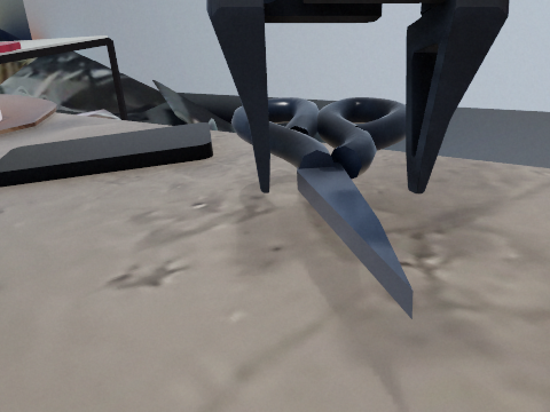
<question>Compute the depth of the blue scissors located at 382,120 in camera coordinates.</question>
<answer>Its depth is about 280 mm.</answer>
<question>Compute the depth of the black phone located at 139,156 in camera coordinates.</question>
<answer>Its depth is about 421 mm.</answer>
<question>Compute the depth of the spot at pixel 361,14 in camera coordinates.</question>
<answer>Its depth is about 255 mm.</answer>
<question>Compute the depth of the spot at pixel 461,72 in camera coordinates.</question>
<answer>Its depth is about 221 mm.</answer>
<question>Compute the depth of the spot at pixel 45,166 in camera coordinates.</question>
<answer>Its depth is about 414 mm.</answer>
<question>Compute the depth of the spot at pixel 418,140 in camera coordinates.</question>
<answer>Its depth is about 244 mm.</answer>
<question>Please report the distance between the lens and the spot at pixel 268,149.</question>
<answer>I'd say 234 mm.</answer>
